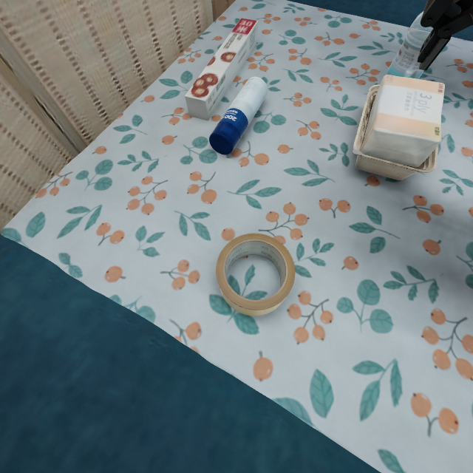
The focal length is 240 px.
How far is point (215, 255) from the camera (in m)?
0.365
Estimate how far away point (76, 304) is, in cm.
33.9
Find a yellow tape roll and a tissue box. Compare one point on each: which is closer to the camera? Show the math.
Yellow tape roll: at (283, 262), depth ≈ 31.2 cm
Tissue box: at (395, 120), depth ≈ 36.2 cm
Depths: 31.2 < 36.2
Closer: yellow tape roll
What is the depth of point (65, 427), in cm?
27.8
